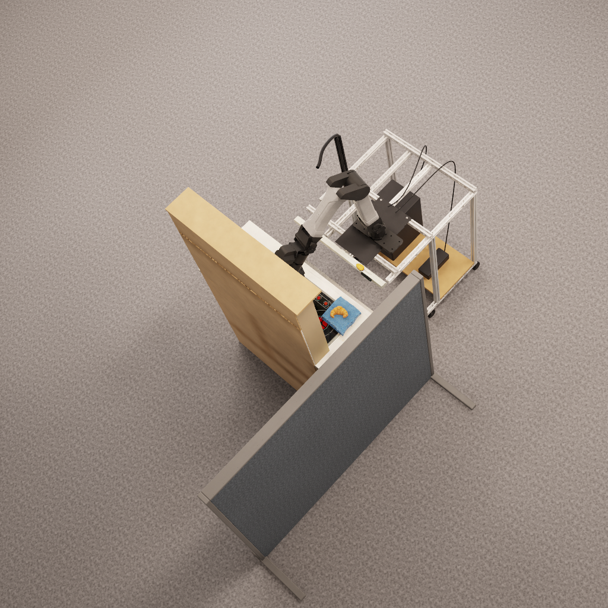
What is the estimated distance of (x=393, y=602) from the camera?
138.04 inches

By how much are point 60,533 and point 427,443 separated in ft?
5.128

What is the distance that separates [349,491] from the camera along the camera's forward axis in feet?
12.231

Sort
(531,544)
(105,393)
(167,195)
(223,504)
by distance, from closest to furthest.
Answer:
(223,504) → (531,544) → (105,393) → (167,195)

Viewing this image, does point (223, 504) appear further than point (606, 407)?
No

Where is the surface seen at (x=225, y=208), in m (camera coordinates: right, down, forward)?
(-0.374, -0.457, 4.449)

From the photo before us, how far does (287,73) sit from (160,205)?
96.4cm

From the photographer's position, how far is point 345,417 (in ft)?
11.106

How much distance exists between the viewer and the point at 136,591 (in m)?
3.689

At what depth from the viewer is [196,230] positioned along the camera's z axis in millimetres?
3121

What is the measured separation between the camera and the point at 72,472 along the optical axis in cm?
396.6

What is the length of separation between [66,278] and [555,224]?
228.1 centimetres

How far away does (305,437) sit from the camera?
125.81 inches

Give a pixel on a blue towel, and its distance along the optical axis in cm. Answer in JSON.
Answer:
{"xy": [342, 322], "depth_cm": 334.0}

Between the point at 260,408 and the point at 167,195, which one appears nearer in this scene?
the point at 260,408

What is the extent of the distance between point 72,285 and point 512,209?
6.804ft

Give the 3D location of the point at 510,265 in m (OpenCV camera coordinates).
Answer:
(0.906, -0.170, 4.061)

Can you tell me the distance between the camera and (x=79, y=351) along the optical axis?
4.228m
